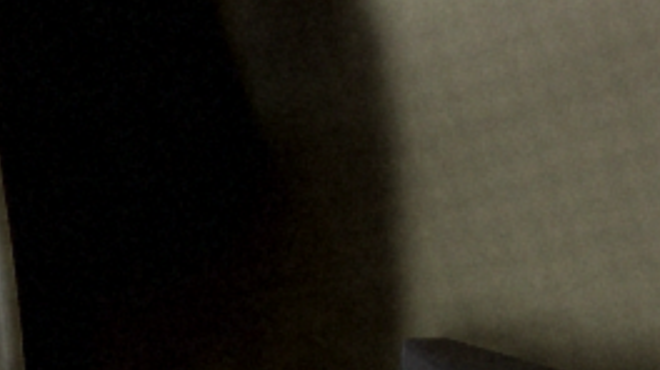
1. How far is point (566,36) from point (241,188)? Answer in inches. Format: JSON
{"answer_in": 1.4}
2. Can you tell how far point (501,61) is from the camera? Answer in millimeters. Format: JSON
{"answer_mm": 135}
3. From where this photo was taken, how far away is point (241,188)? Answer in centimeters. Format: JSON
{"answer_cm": 15.1}
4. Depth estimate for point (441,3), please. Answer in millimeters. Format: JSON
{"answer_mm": 136}
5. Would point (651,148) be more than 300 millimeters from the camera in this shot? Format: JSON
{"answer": false}
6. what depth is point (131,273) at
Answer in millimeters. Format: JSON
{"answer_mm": 161}
